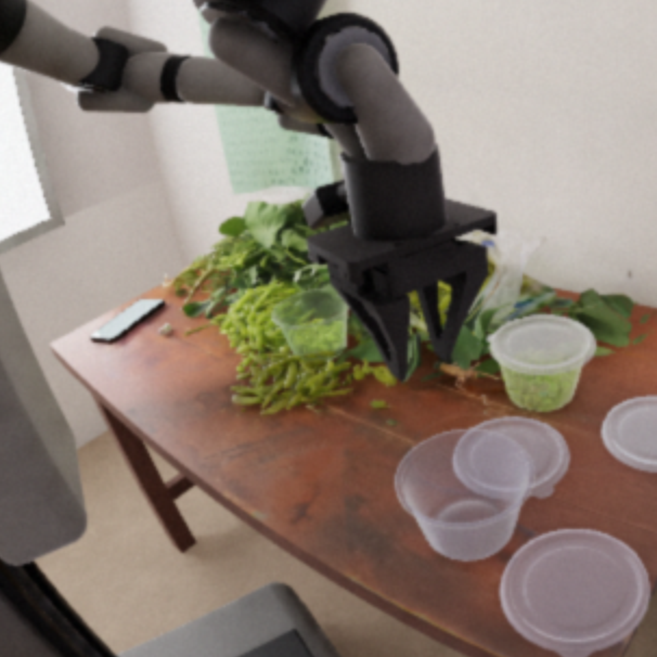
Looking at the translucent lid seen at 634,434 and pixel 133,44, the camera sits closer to the translucent lid seen at 634,434.
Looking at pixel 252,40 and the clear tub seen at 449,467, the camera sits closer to pixel 252,40.
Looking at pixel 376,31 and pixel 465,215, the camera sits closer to pixel 376,31.
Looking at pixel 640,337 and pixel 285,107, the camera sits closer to pixel 285,107.
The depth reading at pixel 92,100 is 64.9 centimetres.
